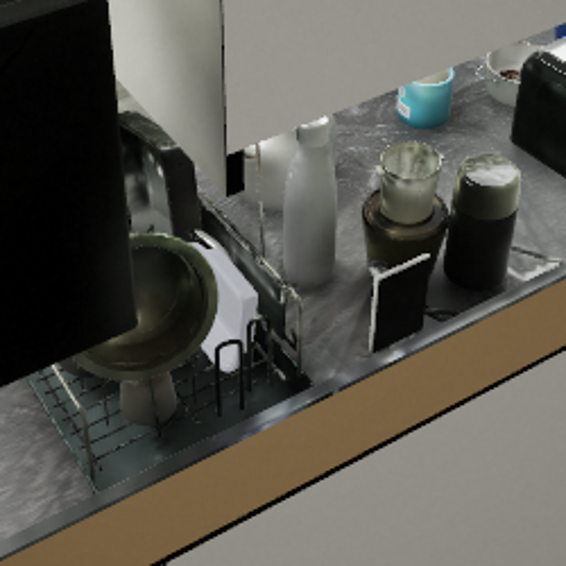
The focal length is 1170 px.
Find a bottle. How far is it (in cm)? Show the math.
Position in the image: (309, 198)
Opposite edges: (283, 213), (337, 213)
Size in pixels = 337 - 283 = 54 px
True size ≈ 6.9 cm
Depth = focal length * true size / size in pixels = 1170 * 6.9 / 54 = 149.5 cm
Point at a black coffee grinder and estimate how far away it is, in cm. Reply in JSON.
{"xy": [496, 189], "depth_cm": 145.7}
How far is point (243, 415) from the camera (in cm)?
138.7
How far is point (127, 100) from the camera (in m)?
3.405
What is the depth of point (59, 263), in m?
0.979
